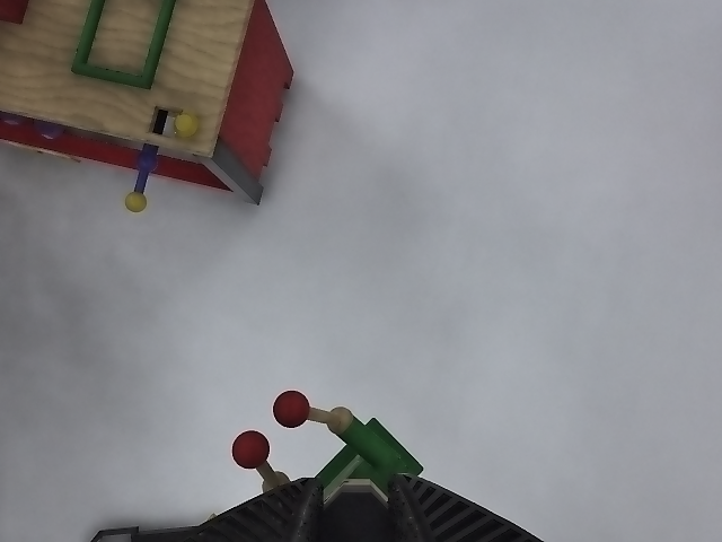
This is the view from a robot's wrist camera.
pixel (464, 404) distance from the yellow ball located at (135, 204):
18.2 cm.
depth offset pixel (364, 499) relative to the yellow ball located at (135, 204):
-11.9 cm.
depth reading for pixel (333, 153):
34.1 cm.
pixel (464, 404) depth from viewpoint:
32.2 cm.
